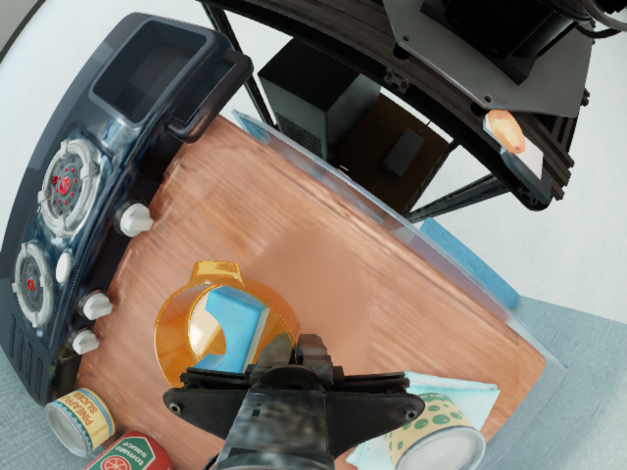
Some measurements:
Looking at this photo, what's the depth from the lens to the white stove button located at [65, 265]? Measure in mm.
Around 166mm.
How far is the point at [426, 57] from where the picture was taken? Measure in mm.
Somewhere near 133mm.
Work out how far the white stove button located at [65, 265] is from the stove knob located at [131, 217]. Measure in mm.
Around 84mm.
